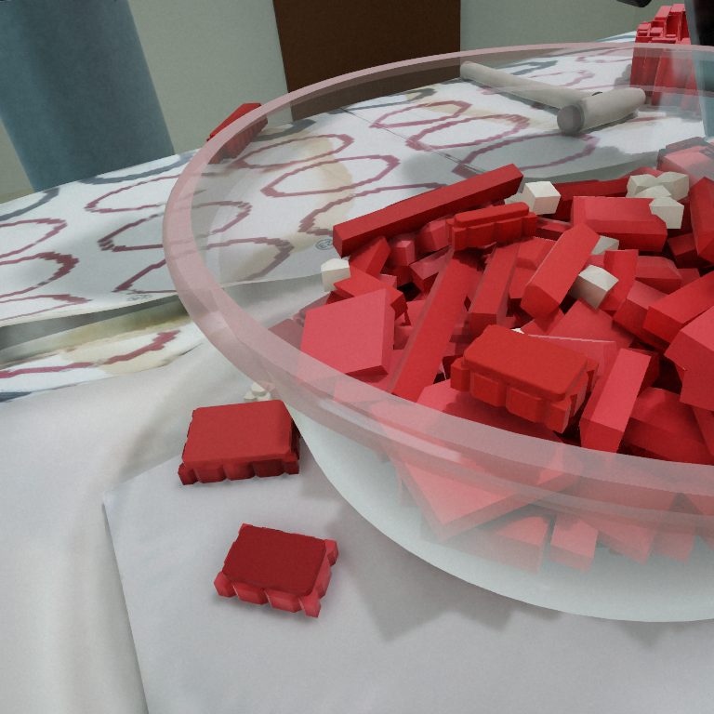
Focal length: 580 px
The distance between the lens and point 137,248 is 27.4 centimeters.
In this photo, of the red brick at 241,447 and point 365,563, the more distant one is the red brick at 241,447.
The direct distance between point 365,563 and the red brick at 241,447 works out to 4.7 centimeters.
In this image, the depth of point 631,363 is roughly 12.3 centimeters.
